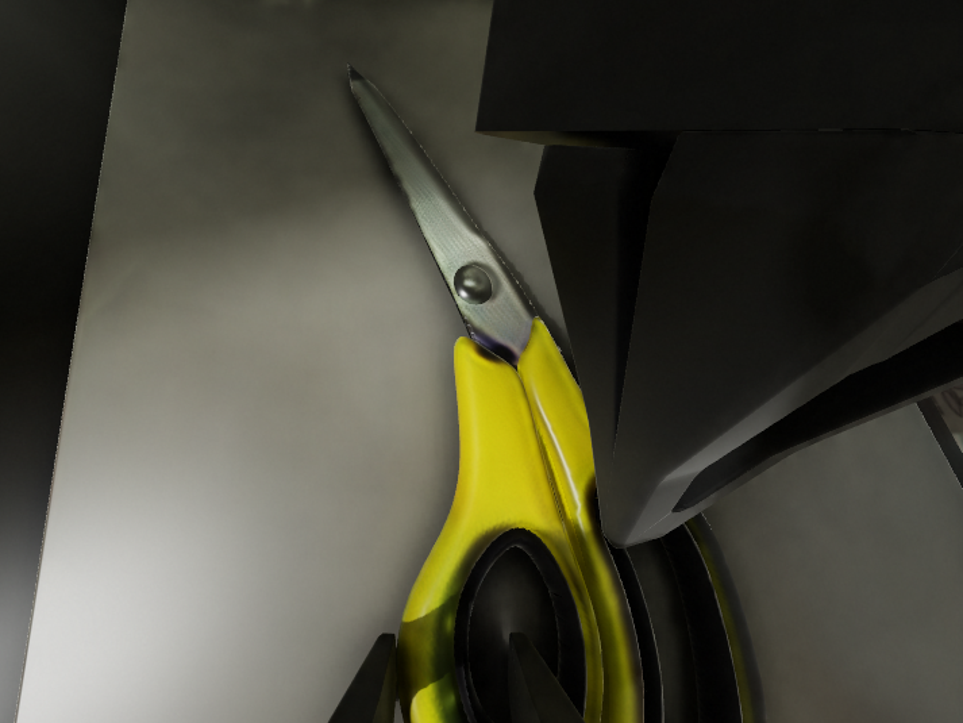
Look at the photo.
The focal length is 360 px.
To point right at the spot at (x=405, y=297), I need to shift thirteen millimetres to the left and seventy-three millimetres up.
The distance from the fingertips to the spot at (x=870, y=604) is one hundred fourteen millimetres.
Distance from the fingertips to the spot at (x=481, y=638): ten millimetres.
